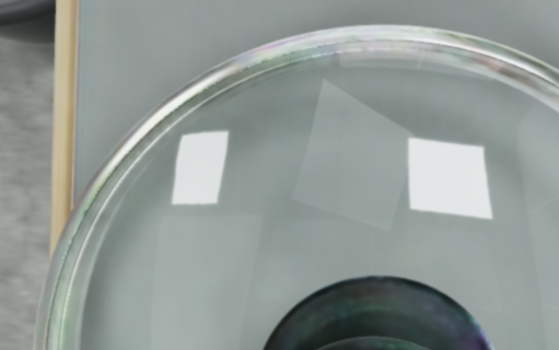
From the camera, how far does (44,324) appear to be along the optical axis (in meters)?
0.17

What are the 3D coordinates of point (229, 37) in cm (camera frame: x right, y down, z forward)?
(-1.6, -4.7, 19.5)

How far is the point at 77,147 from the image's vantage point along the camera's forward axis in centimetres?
20.7

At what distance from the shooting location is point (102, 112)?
205 millimetres

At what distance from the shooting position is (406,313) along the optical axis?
126mm

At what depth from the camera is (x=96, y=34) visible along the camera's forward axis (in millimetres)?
203

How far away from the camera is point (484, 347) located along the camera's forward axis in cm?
12.5

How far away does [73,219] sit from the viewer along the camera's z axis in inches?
6.38

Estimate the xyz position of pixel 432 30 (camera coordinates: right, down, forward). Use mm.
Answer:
(41, -38, 141)

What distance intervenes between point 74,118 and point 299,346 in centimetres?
12.2

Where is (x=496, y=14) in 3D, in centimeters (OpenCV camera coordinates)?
(7.3, -5.4, 17.7)

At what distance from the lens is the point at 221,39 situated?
195 mm

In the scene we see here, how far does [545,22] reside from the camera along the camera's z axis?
174 millimetres
